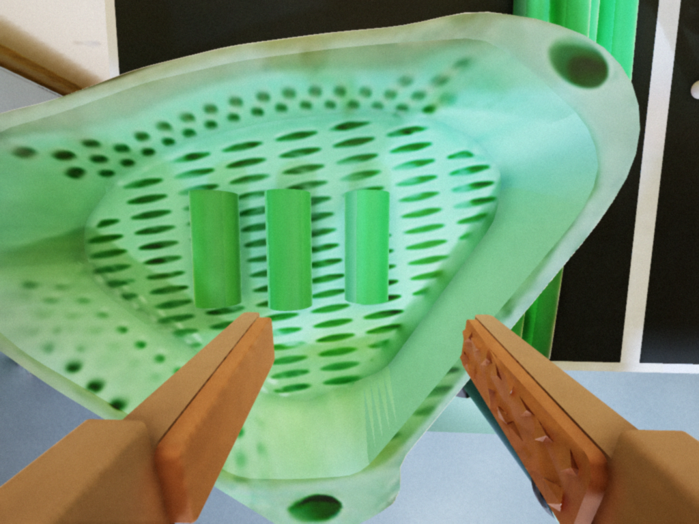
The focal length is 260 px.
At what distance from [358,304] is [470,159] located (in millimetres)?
132

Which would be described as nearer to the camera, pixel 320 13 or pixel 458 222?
pixel 458 222

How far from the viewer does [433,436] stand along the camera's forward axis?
3.676 feet

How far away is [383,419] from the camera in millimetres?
164

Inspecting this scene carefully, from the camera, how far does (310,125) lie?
0.190 meters

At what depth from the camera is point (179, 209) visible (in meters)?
0.198

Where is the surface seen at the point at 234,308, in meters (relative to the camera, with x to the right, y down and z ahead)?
(-0.089, 0.036, 0.204)

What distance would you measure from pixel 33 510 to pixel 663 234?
0.470m

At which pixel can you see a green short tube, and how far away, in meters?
(222, 273), 0.173 meters

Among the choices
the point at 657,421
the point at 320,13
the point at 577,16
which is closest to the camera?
the point at 577,16

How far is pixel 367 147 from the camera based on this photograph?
0.190 metres

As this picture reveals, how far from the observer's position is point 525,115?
0.486ft

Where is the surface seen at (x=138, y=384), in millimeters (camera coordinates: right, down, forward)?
(-133, 77, 167)

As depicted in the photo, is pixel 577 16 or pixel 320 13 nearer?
pixel 577 16

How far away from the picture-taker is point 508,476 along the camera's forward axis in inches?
44.36

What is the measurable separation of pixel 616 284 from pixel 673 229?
0.084 metres

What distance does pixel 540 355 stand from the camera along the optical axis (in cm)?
4.8

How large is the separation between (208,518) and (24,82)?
5.483 ft
